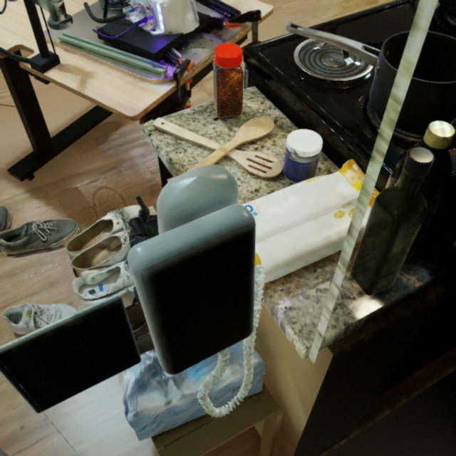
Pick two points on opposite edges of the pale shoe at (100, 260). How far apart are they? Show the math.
Real span: about 17.1 cm
Edge pixels: (74, 275), (130, 244)
Span in pixels = sqrt((130 - 74)^2 + (275 - 244)^2) = 64 px
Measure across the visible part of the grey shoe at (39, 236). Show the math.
Real span: about 11.2 cm
Edge pixels: (36, 220), (42, 249)
Span in pixels = sqrt((42 - 36)^2 + (249 - 220)^2) = 30 px
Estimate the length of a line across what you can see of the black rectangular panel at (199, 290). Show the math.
Real span: about 10.1 cm
Edge pixels: (144, 314), (255, 268)
Span in pixels = sqrt((255 - 144)^2 + (314 - 268)^2) = 120 px
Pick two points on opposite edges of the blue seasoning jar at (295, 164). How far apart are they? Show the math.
Real span: about 6.3 cm
Edge pixels: (283, 162), (316, 168)
Span in pixels = sqrt((316 - 283)^2 + (168 - 162)^2) = 34 px
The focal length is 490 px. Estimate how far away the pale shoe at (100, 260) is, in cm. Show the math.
Distance from the camera = focal length * real span / span in pixels = 490 * 17.1 / 64 = 130.9 cm
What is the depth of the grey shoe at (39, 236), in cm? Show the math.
Distance from the camera = focal length * real span / span in pixels = 490 * 11.2 / 30 = 182.9 cm
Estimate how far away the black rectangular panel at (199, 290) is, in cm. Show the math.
Distance from the camera = focal length * real span / span in pixels = 490 * 10.1 / 120 = 41.2 cm
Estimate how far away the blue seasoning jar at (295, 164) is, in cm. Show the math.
Distance from the camera = focal length * real span / span in pixels = 490 * 6.3 / 34 = 90.8 cm
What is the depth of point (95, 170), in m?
2.165
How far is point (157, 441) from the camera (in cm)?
101.5
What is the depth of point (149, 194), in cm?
207.6
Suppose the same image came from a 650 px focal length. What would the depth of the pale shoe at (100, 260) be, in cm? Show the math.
Distance from the camera = focal length * real span / span in pixels = 650 * 17.1 / 64 = 173.7 cm
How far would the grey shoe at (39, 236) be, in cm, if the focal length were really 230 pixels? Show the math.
Distance from the camera = focal length * real span / span in pixels = 230 * 11.2 / 30 = 85.9 cm
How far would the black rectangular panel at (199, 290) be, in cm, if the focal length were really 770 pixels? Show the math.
Distance from the camera = focal length * real span / span in pixels = 770 * 10.1 / 120 = 64.8 cm
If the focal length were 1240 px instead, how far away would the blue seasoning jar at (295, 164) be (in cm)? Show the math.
Distance from the camera = focal length * real span / span in pixels = 1240 * 6.3 / 34 = 229.8 cm
